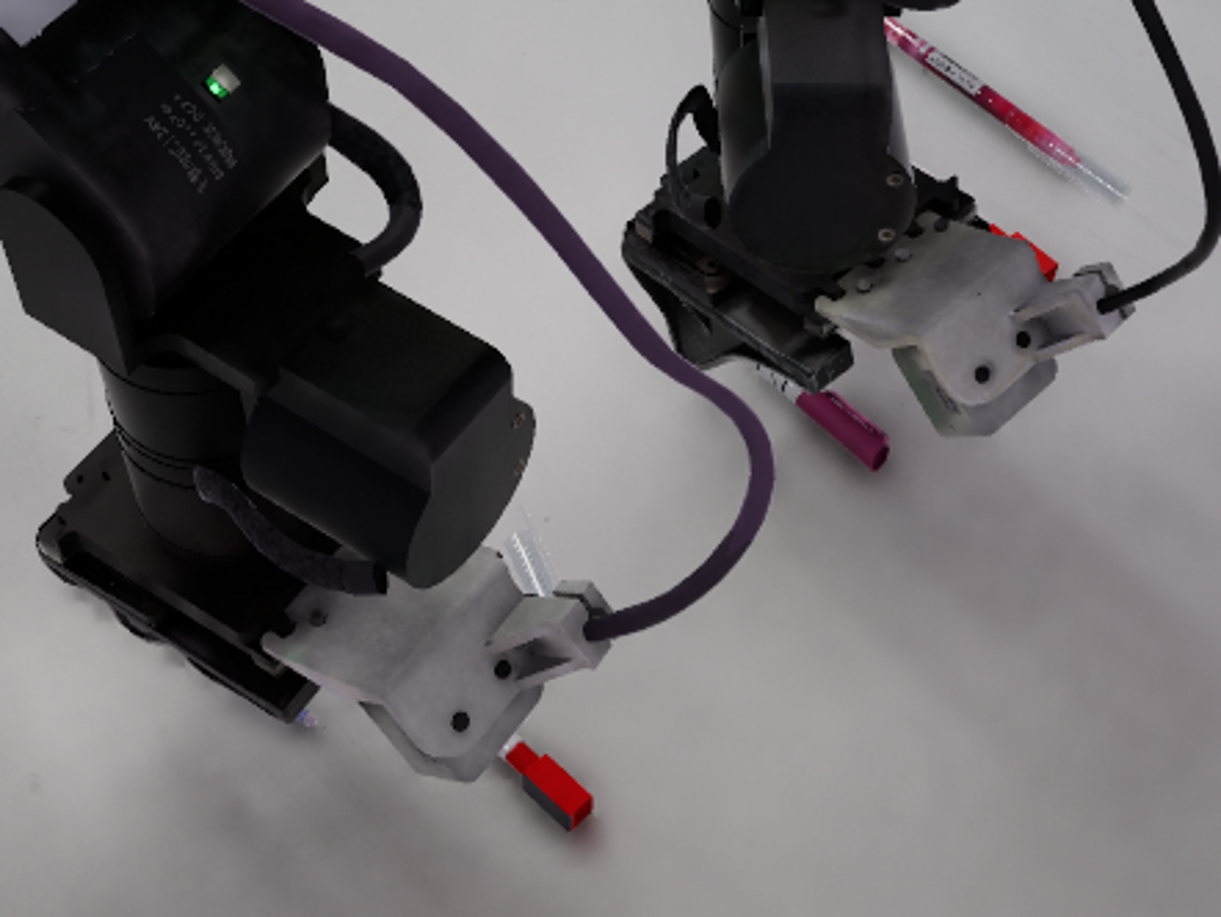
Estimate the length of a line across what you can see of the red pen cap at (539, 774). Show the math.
Actual span ≈ 3.6 cm
Opposite edges: (513, 748), (585, 820)
Apparent span = √((585 − 513)² + (820 − 748)²) = 102 px
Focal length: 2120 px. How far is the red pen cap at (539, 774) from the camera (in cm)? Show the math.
Distance from the camera = focal length × actual span ÷ apparent span = 2120 × 3.6 ÷ 102 = 74.8 cm
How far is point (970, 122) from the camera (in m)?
0.947
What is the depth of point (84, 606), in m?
0.787
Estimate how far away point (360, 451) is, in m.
0.535
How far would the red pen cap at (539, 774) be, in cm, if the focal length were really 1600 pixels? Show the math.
Distance from the camera = focal length × actual span ÷ apparent span = 1600 × 3.6 ÷ 102 = 56.5 cm
